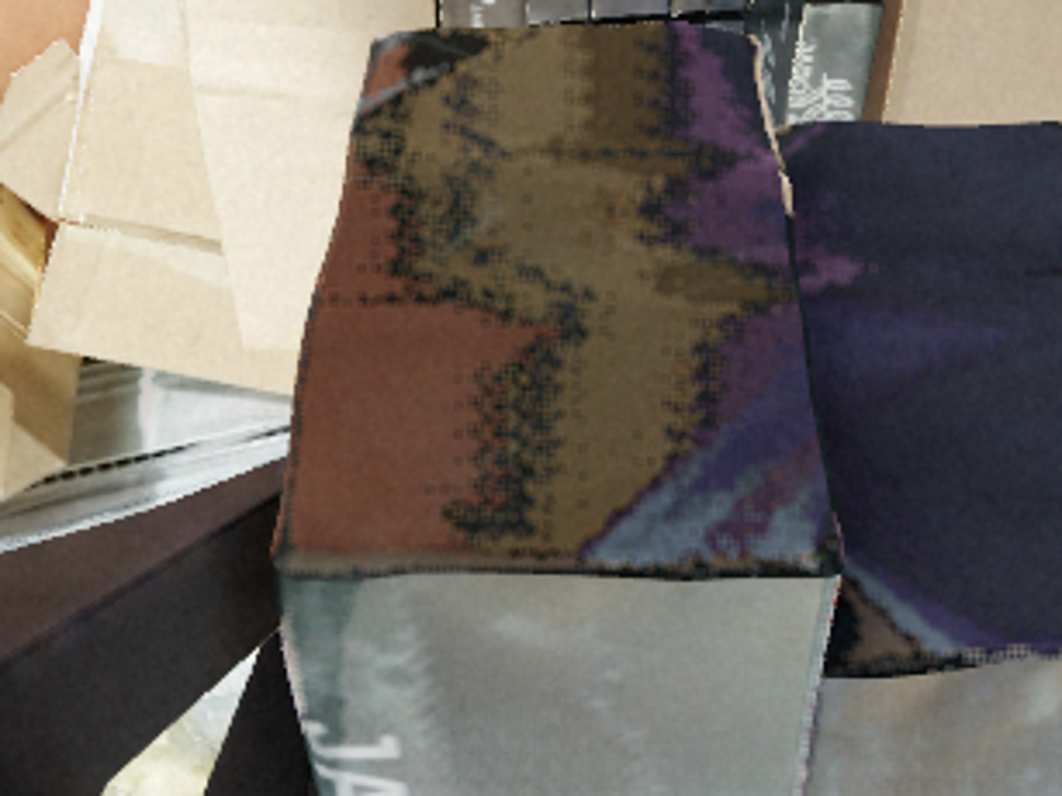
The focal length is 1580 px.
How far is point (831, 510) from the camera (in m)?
0.099
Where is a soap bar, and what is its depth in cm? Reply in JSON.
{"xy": [648, 430], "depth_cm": 10.3}
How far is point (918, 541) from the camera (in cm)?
11.1
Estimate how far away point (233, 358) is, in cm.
164.4
